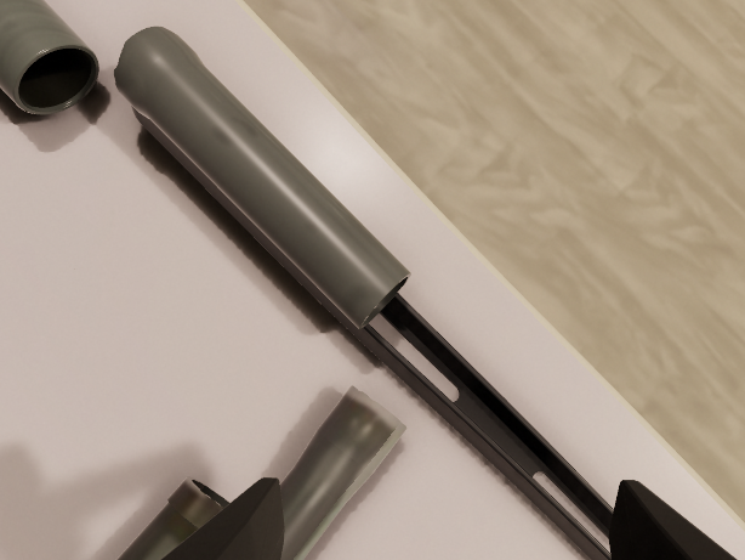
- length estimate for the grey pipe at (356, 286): 4.7 inches
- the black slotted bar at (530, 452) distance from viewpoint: 9.5 inches
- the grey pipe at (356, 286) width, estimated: 1.0 inches
